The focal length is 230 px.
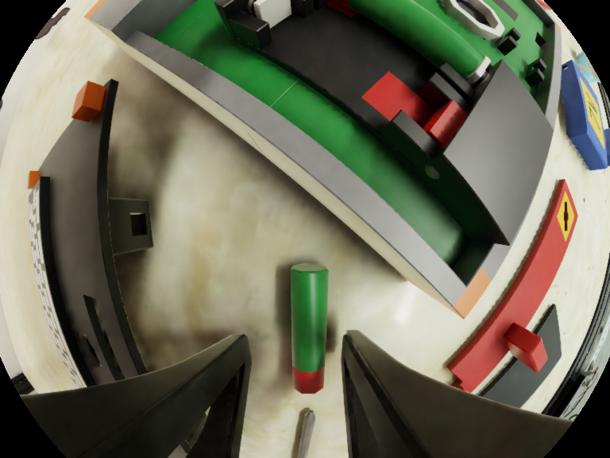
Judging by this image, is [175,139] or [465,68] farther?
[175,139]

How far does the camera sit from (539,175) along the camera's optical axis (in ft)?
0.113

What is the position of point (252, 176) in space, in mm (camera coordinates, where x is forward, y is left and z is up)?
(79, 19, 19)

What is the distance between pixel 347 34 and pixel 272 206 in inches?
2.40

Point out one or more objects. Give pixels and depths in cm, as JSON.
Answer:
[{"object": "keyboard", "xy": [73, 269], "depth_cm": 5.6}, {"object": "green-handled rod", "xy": [307, 422], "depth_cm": 7.9}, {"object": "red rectangular panel", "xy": [549, 242], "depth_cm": 7.2}]

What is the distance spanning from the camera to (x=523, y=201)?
3.5cm

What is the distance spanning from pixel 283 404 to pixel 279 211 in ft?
0.290

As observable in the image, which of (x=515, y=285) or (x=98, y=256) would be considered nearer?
(x=98, y=256)

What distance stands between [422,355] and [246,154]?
0.367 feet

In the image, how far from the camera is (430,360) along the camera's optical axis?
82mm

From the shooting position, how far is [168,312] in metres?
0.083

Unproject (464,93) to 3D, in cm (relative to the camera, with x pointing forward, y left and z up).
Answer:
(3.9, -3.9, 3.3)

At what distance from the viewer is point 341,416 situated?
0.085 m

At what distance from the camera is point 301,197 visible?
0.079 metres

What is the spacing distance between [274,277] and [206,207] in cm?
3.7

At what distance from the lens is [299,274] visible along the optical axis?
6.9 cm

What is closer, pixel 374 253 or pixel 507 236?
pixel 507 236

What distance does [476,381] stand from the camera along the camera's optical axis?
7.7cm
